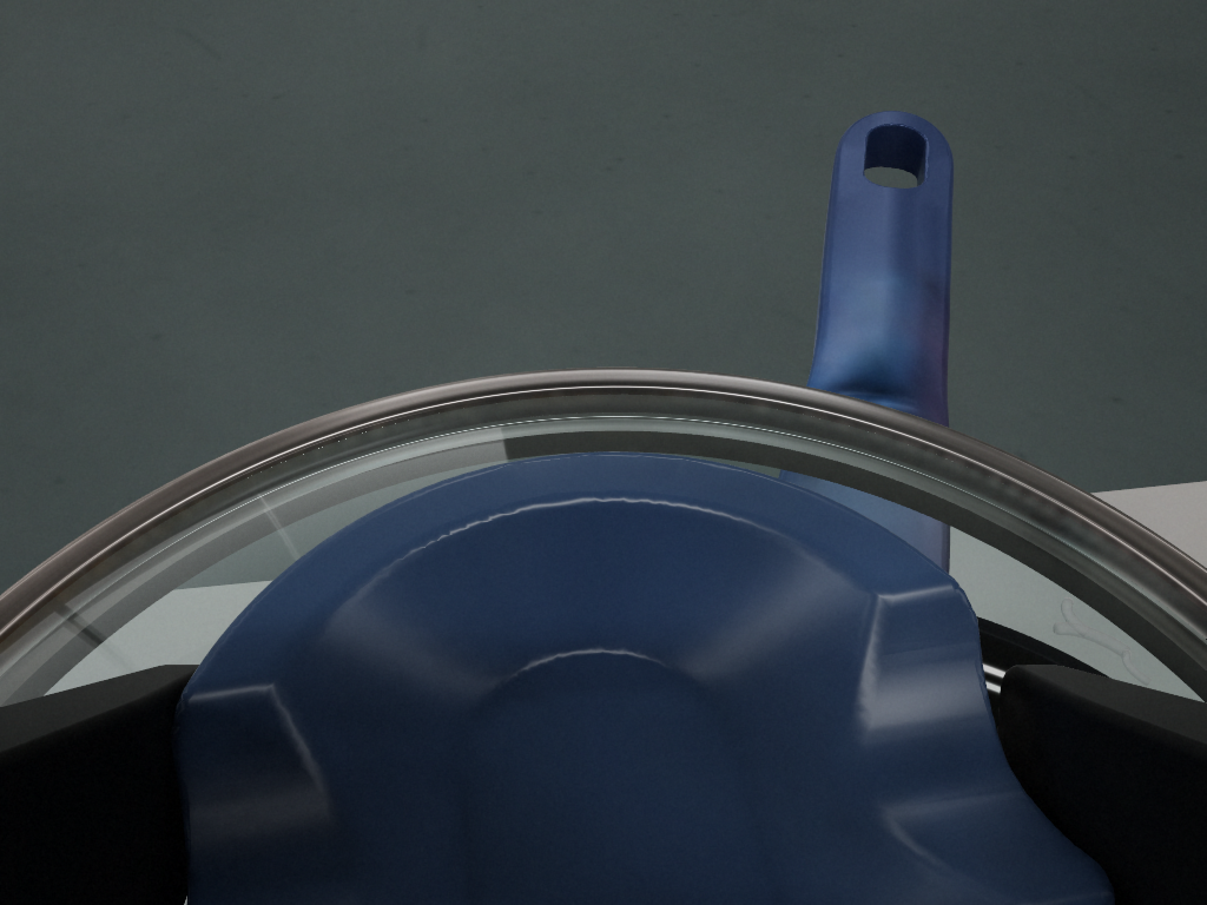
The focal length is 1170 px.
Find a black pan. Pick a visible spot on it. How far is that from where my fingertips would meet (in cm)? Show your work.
Where the fingertips would meet: at (592, 738), depth ≈ 9.1 cm
Black pan: at (872, 328), depth ≈ 25.6 cm
Forward = object depth - fingertip depth = 25.6 - 9.1 = 16.5 cm
Right of the fingertips ≈ 6.0 cm
Down from the fingertips ≈ -4.9 cm
Straight-line distance = √(forward² + right² + down²) = √(16.5² + 6.0² + (-4.9)²) = 18.2 cm
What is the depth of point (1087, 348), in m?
1.560
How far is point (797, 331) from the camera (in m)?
1.583
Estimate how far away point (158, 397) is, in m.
1.487
